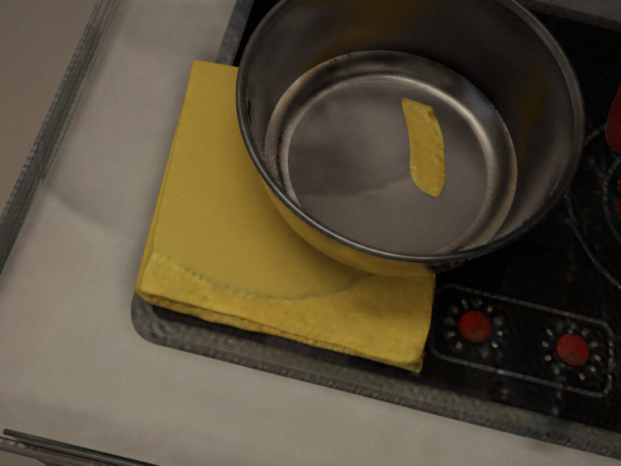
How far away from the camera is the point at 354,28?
0.993ft

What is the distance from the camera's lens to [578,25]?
34.6 centimetres

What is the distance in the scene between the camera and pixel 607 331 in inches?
11.30

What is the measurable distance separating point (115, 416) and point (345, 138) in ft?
0.434

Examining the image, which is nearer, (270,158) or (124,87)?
(270,158)

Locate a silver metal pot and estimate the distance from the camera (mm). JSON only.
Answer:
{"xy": [358, 191], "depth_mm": 294}

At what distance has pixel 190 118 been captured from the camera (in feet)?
0.987

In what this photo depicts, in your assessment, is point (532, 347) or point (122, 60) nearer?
point (532, 347)

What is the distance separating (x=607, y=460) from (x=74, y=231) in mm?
207

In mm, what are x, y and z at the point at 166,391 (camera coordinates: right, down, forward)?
(-49, 54, 267)

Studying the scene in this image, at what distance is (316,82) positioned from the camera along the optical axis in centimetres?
30.9

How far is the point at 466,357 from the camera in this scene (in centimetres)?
27.8

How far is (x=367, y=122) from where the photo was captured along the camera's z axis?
30.7cm

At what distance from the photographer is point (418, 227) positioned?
290mm

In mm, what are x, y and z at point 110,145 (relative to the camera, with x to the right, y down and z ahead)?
(-78, -34, 304)

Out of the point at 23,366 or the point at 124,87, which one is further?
the point at 124,87

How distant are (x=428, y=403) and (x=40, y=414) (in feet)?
0.430

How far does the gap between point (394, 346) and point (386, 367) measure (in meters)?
0.010
